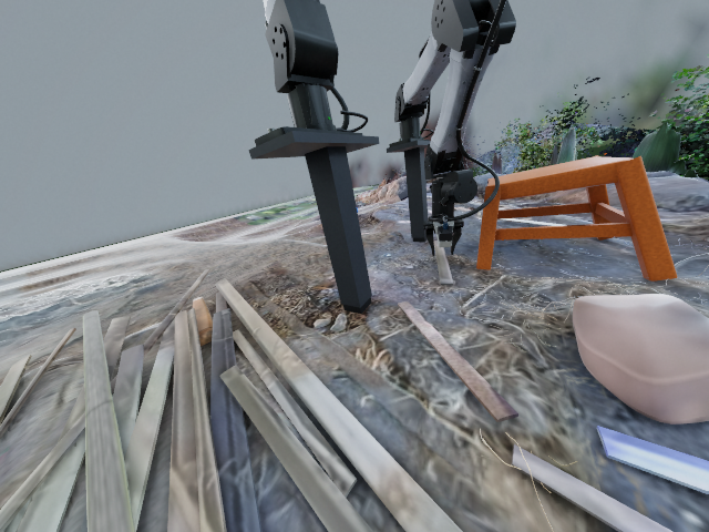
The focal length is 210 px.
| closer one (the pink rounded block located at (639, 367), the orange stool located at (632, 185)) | the pink rounded block |
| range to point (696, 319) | 23.9 cm |
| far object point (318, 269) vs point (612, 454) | point (318, 269) |
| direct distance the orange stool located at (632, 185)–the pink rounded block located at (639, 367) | 37.8 cm |
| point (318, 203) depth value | 38.8 cm |
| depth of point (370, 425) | 24.5 cm |
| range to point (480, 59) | 35.9 cm |
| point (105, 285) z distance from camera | 89.3 cm |
